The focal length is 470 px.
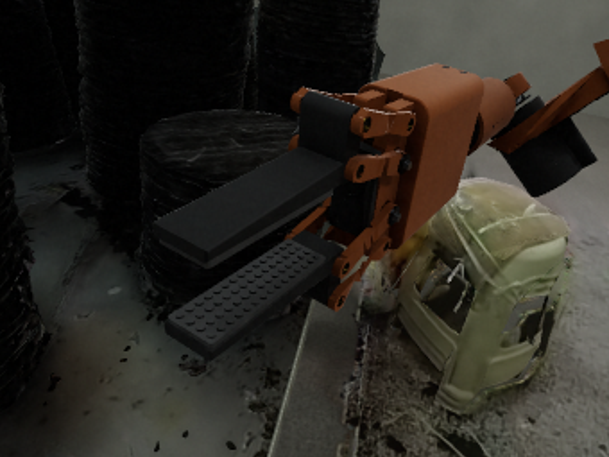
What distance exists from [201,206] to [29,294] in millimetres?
408

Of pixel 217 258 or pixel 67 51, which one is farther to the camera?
pixel 67 51

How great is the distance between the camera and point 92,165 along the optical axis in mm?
763

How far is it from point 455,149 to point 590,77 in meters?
0.14

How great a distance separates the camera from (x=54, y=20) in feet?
3.05

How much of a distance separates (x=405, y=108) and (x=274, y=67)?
0.65 metres

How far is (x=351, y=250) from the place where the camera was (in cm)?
20.9

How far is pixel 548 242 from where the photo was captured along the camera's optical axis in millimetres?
1084

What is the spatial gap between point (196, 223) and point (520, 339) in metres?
1.22

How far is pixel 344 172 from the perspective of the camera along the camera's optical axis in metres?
0.18

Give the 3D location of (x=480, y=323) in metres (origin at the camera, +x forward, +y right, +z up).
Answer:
(1.127, 0.446, -0.240)

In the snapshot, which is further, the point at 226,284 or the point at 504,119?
the point at 504,119

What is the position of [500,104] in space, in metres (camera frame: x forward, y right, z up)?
(0.321, 0.142, 0.089)

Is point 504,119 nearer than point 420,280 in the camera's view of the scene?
Yes

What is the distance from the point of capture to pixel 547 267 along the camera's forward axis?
3.492 feet

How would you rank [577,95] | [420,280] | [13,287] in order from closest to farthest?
[577,95]
[13,287]
[420,280]

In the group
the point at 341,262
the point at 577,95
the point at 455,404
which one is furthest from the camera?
the point at 455,404

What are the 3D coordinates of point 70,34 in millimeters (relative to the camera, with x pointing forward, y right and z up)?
(941, -409, 349)

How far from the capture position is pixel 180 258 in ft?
1.78

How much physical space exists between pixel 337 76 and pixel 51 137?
0.49 meters

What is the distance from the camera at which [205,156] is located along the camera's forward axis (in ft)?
1.67

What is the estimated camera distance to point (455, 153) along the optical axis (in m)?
0.27

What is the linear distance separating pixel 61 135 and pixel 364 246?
0.83m
